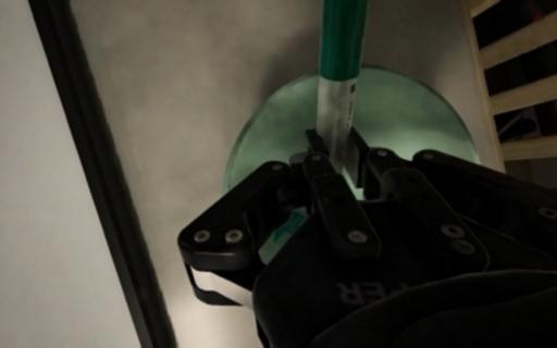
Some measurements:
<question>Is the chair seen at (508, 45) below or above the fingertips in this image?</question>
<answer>The chair seen at (508, 45) appears above the fingertips in the image.</answer>
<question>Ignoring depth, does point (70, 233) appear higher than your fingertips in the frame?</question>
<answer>Nope.</answer>
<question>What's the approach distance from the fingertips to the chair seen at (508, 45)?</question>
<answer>About 160 millimetres, forward only.</answer>
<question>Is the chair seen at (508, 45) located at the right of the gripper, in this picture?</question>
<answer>Yep</answer>
